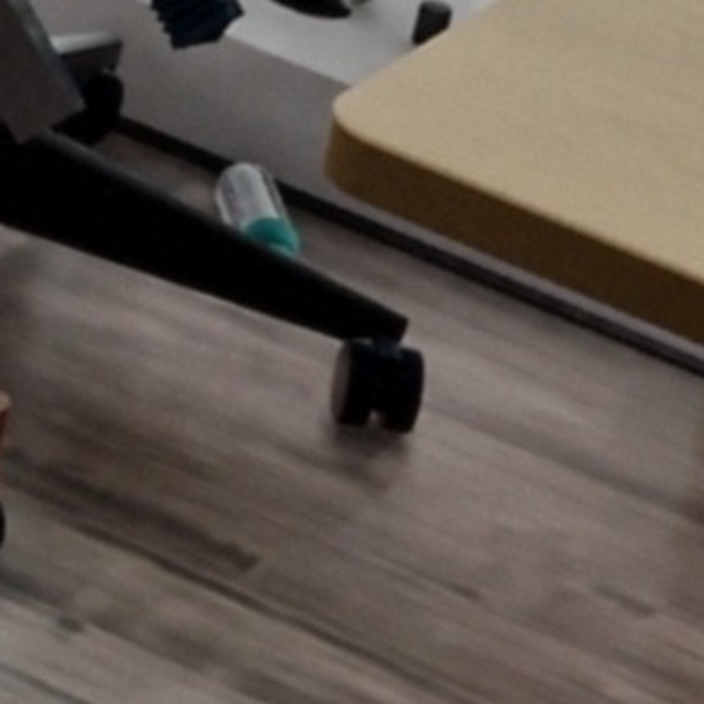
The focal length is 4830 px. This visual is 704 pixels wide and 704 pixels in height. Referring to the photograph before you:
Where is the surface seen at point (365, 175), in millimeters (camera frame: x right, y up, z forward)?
(4, 57, 1550)

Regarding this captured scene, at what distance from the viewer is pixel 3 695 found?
2.60 metres

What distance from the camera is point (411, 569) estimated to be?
2.83 meters

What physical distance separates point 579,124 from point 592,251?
82 mm

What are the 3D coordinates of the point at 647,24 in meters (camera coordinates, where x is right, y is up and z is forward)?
(0.103, 0.114, 1.683)

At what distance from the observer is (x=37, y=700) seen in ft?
8.55

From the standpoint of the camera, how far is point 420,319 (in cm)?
312.4

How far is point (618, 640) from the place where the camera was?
280.6cm

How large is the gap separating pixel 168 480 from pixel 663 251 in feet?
4.46

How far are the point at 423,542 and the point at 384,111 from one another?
51.50 inches

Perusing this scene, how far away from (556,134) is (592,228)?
68 millimetres

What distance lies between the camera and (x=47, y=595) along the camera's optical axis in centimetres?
270.8

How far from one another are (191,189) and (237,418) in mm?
317

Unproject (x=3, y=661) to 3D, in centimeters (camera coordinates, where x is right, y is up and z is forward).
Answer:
(-19.0, -16.9, 263.4)

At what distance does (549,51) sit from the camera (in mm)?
1641

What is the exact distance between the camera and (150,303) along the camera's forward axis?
3.06 metres

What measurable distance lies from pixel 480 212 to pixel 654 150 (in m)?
0.08

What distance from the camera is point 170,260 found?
2946 mm
